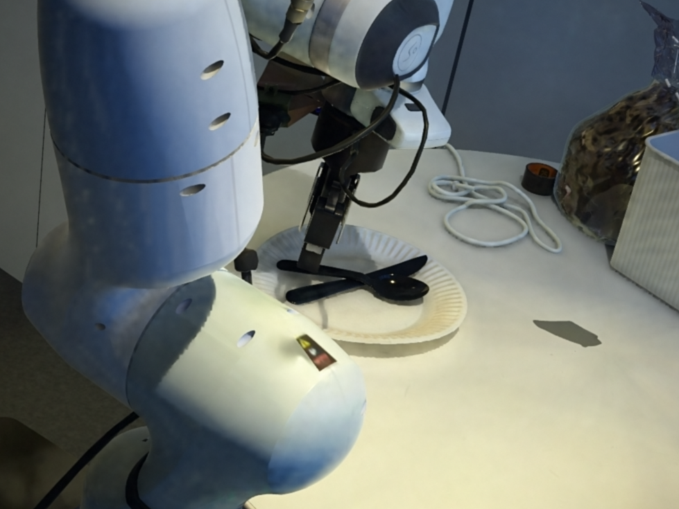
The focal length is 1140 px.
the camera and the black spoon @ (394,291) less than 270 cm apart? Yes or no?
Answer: Yes.
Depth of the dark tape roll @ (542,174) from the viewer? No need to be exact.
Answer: 148 cm.
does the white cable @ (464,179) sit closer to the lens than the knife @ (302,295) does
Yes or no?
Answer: No.
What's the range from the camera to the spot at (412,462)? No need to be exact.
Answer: 95 cm.
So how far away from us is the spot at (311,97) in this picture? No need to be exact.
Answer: 105 cm.
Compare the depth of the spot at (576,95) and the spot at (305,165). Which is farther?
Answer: The spot at (576,95).
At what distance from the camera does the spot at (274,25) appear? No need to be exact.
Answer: 94 cm.
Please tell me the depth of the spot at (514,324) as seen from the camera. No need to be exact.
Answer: 118 cm.
